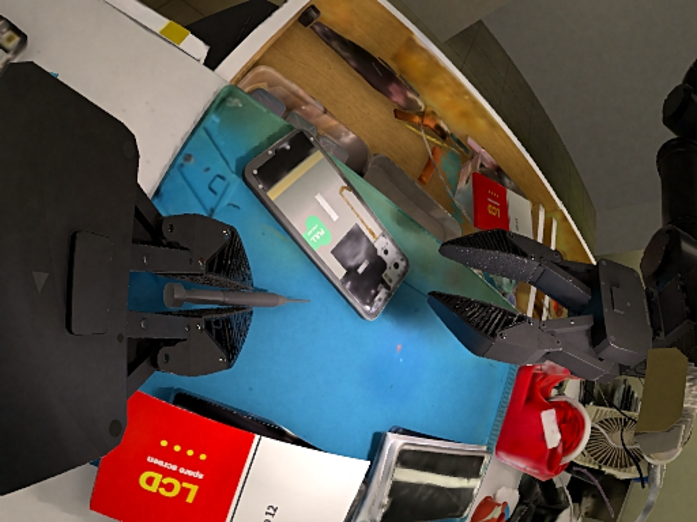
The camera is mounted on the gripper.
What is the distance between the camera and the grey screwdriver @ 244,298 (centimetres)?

19.1 cm

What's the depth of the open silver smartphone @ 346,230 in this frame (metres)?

0.265 m

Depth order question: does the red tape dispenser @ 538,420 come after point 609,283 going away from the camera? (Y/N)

Y

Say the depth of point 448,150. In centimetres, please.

52.0 cm

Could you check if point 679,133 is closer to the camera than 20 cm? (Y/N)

N

